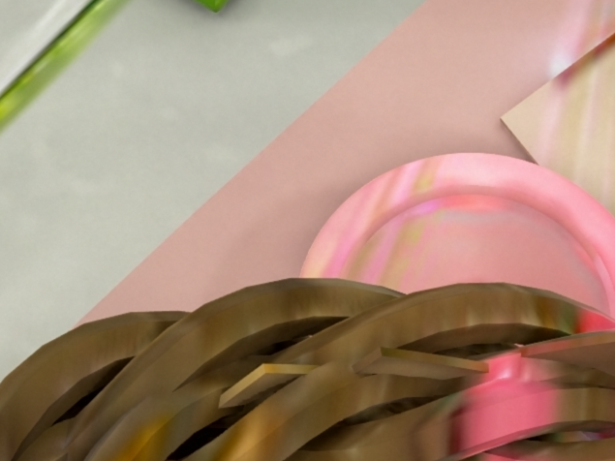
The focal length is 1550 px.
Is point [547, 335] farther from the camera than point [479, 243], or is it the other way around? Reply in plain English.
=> Of point [547, 335] and point [479, 243], the one farther from the camera is point [479, 243].
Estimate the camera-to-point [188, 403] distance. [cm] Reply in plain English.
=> The distance from the camera to point [188, 403] is 15.9 cm.
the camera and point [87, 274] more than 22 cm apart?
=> yes
